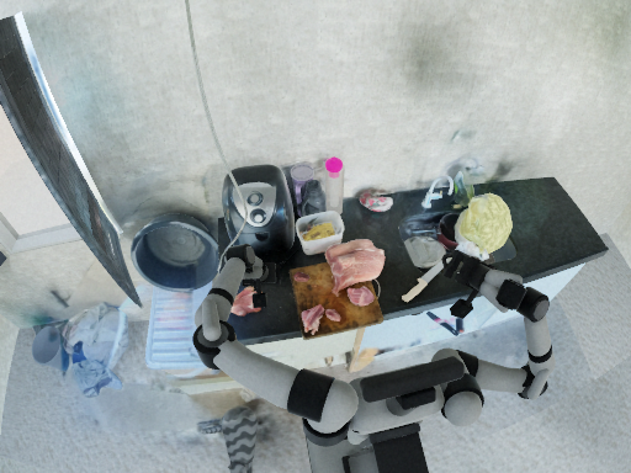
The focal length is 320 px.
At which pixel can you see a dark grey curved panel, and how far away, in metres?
(15, 84), 0.543 metres

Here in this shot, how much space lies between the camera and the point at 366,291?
3.657 feet

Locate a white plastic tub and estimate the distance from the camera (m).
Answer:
(321, 245), 1.282 m

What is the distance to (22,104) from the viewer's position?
58.2 cm

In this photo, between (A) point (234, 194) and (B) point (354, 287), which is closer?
(A) point (234, 194)

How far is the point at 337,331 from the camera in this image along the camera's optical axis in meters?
1.092

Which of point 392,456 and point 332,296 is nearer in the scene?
point 392,456

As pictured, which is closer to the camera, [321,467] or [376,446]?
[376,446]

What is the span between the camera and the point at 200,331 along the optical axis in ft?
1.960

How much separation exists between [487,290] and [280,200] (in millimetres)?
768

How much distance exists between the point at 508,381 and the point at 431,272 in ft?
2.060

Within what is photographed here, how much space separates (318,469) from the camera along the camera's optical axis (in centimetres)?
135.0

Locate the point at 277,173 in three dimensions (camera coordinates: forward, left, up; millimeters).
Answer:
(1177, 139, 234)

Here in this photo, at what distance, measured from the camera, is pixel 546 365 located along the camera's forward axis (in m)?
0.602

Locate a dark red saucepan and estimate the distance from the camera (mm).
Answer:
[447,221], 1528 mm

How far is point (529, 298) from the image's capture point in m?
0.567

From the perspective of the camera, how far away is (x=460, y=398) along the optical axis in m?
0.545

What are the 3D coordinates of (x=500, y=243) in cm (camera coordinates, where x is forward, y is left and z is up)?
(133.3, -85.8, -3.1)

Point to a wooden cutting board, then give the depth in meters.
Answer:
[348, 314], 1.127 meters

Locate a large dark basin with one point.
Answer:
[158,244]

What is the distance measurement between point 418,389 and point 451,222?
4.036 ft

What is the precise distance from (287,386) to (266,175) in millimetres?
809

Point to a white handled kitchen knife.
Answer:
(434,272)
